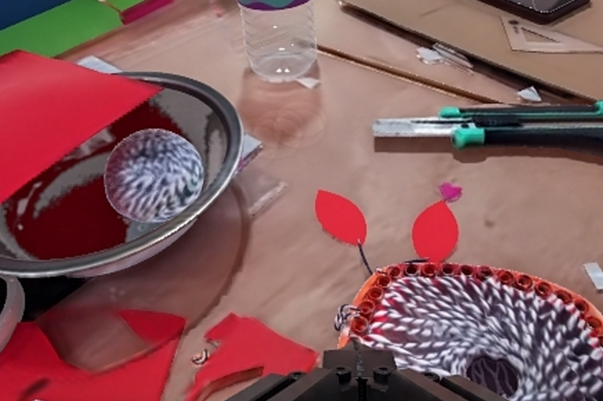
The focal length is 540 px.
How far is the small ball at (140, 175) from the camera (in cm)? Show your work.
Physical span ≈ 5.3 cm
Opposite edges: (104, 175), (203, 175)
Apparent span = 203 - 104 = 99 px
Distance from the camera = focal length * physical span / apparent span = 540 * 5.3 / 99 = 28.9 cm
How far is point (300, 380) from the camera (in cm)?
14.2
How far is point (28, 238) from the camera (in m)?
0.308
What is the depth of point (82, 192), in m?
0.337
